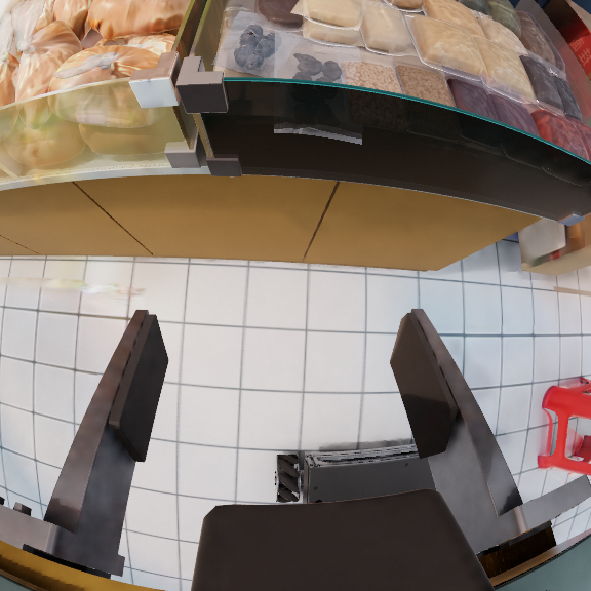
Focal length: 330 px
**Question:** Is 7.6in more than the distance from the fingertips to pixel 118,70?
[A] Yes
[B] No
**Answer:** B

